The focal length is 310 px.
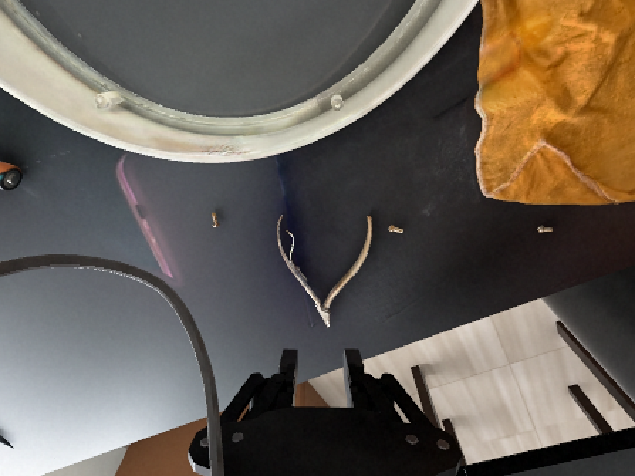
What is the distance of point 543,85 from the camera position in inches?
5.40

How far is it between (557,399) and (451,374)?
1.867 ft

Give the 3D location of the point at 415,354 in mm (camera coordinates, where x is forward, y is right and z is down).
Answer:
(1320, 406, 478)

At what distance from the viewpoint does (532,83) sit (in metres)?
0.139

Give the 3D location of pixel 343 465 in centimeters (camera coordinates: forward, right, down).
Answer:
(10.0, 0.8, 7.0)

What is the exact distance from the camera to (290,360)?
0.163 m

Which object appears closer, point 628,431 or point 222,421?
point 222,421

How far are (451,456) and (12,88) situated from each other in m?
0.201

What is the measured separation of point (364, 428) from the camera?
11.5 centimetres

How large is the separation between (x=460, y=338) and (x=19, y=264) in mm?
1419

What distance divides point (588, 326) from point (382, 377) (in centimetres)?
31.0

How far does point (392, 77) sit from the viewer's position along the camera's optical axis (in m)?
0.116

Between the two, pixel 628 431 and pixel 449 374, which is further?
pixel 449 374

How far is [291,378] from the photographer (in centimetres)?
14.8

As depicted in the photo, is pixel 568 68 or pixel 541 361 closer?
pixel 568 68

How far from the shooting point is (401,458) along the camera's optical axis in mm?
103

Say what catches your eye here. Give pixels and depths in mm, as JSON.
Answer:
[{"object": "metal nippers", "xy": [340, 284], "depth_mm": 204}]

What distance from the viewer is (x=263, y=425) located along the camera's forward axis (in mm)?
115
